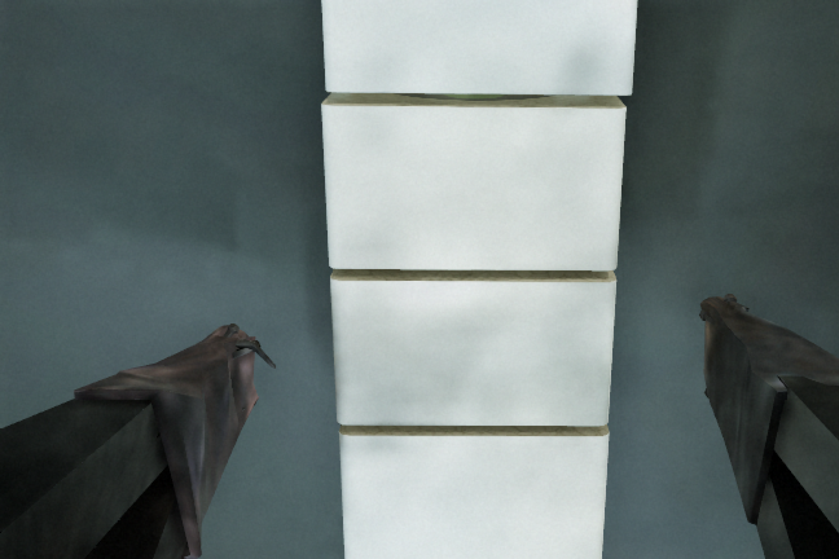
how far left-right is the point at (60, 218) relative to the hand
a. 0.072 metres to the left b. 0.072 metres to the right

a. 0.072 metres to the left

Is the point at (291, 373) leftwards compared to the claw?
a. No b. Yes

b. Yes

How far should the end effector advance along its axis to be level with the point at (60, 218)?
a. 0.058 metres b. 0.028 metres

b. 0.028 metres

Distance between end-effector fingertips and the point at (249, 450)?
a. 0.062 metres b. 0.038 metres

a. 0.062 metres

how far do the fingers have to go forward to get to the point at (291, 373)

0.020 metres

